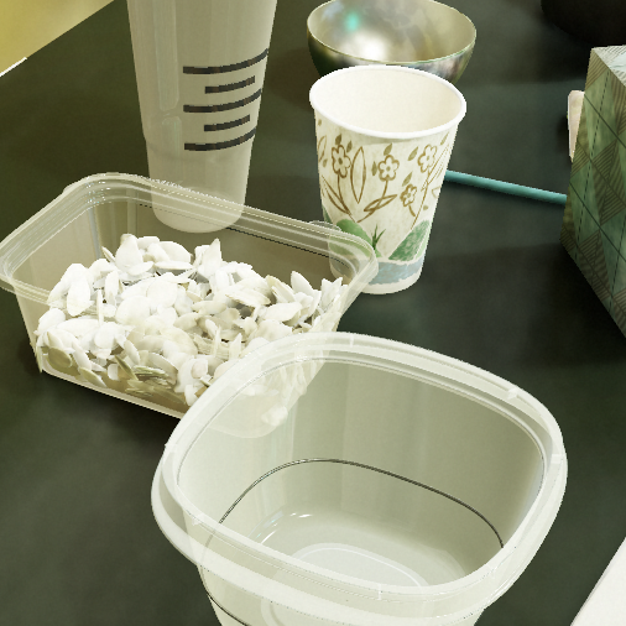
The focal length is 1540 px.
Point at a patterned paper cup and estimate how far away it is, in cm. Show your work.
Location: (397, 157)
Endpoints: (383, 65), (409, 286)
Size in the image = √((409 − 383)² + (286 − 65)²) = 223 px
Physical size ≈ 13.1 cm
Distance from the camera = focal length × physical size ÷ size in the image = 1540 × 13.1 ÷ 223 = 90.5 cm
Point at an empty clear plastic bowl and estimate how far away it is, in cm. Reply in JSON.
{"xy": [454, 515], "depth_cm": 71.2}
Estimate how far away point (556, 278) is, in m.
0.922
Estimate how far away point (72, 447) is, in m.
0.781
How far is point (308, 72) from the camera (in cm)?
115.7
